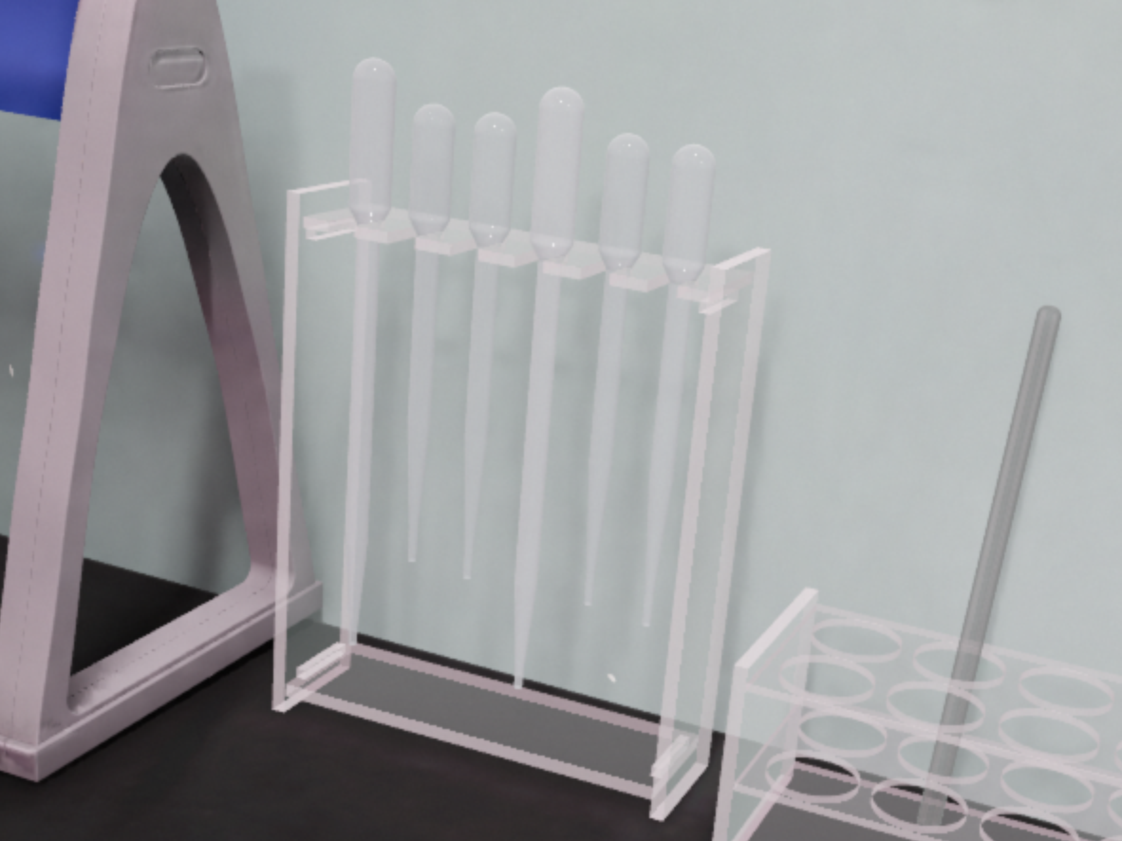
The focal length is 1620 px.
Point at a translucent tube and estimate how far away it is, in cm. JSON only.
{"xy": [494, 152], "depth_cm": 51.9}
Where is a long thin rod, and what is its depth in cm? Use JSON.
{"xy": [976, 600], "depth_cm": 53.5}
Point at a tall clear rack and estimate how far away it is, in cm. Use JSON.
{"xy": [431, 705], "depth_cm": 58.8}
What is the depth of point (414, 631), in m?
0.662
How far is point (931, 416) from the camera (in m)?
0.560
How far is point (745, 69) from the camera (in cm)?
54.9
